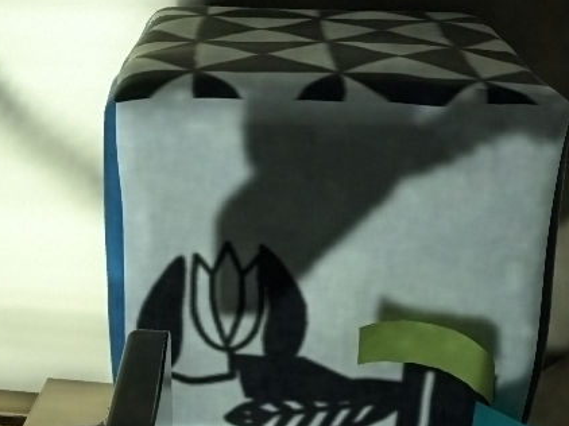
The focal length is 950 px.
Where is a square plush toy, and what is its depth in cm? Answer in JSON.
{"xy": [271, 209], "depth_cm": 16.8}
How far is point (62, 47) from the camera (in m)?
0.25
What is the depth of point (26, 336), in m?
0.27
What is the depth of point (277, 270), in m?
0.17
